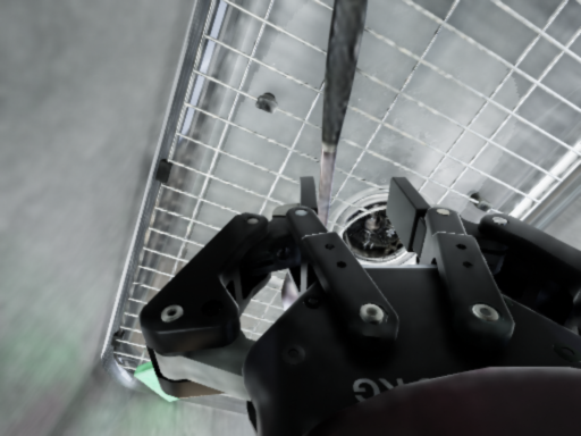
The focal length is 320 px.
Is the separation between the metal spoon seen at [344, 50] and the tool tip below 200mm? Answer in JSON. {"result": true}
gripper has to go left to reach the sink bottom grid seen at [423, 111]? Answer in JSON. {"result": false}
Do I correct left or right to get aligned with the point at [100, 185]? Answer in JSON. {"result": "left"}
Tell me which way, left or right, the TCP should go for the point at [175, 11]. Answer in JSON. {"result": "left"}
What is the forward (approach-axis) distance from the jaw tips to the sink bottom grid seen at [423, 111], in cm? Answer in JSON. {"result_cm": 14.8}
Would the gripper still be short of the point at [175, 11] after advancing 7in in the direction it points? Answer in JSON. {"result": false}
